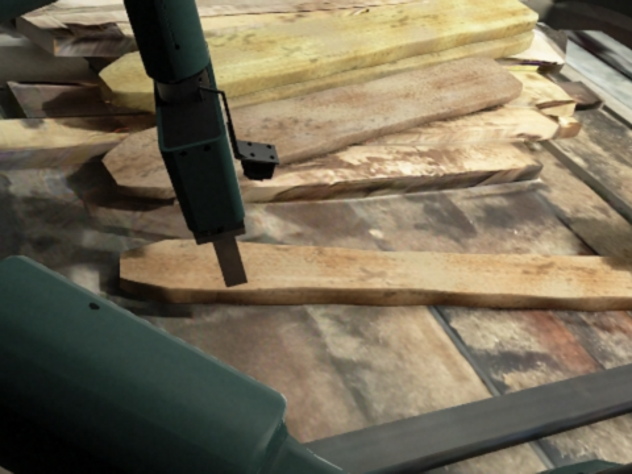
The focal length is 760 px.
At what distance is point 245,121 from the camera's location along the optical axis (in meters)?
0.81

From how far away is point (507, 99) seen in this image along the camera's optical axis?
3.223 feet

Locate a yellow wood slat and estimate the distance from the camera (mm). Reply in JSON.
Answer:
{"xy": [271, 59], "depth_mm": 855}

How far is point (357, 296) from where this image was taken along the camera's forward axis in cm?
68.4

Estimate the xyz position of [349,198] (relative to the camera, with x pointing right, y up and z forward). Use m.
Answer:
(0.037, 0.042, 0.829)

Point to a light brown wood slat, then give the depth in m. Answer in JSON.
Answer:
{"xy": [339, 283], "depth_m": 0.676}

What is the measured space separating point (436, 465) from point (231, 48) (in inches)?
20.24

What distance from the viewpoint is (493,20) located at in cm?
104.9

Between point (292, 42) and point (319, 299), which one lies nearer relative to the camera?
point (319, 299)

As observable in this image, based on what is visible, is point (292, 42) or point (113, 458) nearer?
point (113, 458)

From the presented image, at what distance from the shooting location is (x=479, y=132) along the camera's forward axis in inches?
37.08

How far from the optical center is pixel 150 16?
49.4cm

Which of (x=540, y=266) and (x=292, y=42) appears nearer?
(x=540, y=266)

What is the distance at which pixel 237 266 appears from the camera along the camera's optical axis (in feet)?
1.99

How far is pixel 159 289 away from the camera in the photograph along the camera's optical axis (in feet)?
2.07

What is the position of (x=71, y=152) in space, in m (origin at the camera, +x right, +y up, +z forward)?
(-0.246, 0.086, 0.766)

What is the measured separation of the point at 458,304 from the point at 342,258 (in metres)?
0.12

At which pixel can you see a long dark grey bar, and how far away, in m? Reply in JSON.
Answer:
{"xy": [582, 400], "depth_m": 0.627}

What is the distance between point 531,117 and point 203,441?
852 mm

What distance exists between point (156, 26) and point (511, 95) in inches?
23.82
